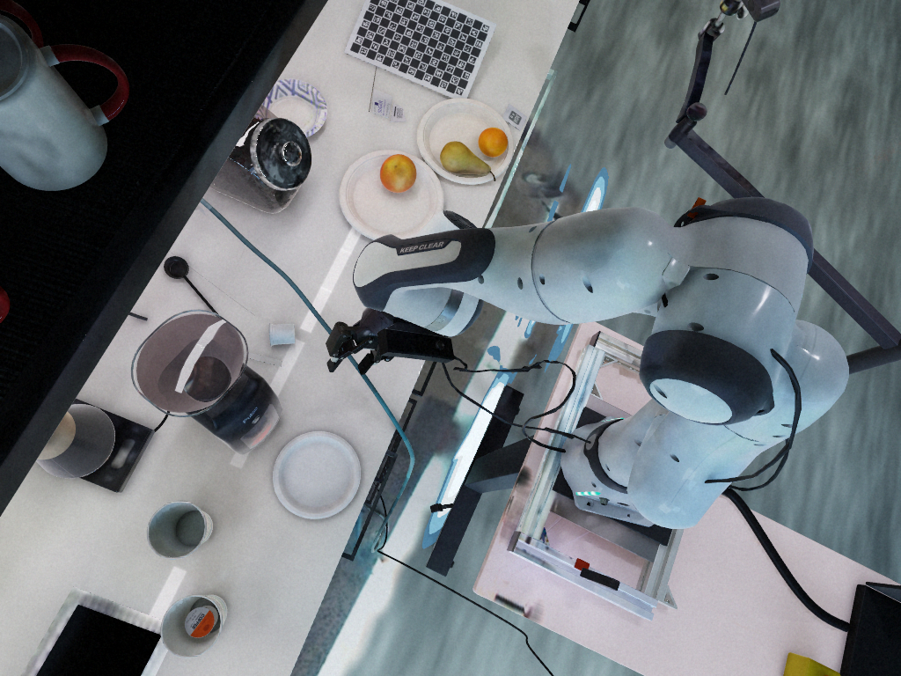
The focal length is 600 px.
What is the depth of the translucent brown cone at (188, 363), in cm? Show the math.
True span ≈ 14.3 cm
Opposite edges: (149, 403), (229, 323)
Span in pixels = √((229 − 149)² + (403 − 323)²) = 113 px
Distance = focal length × true span / span in pixels = 600 × 14.3 / 113 = 75.9 cm
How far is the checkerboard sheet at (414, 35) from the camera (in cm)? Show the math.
True span ≈ 30.1 cm
Opposite edges: (359, 12), (481, 63)
Span in pixels = √((481 − 359)² + (63 − 12)²) = 132 px
Distance = focal length × true span / span in pixels = 600 × 30.1 / 132 = 136.8 cm
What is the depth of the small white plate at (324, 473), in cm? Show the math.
True span ≈ 15.6 cm
Opposite edges: (316, 431), (316, 519)
Span in pixels = 519 − 431 = 88 px
Distance = focal length × true span / span in pixels = 600 × 15.6 / 88 = 106.4 cm
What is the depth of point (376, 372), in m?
1.172
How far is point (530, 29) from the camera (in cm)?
147.6
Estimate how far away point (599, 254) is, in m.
0.520
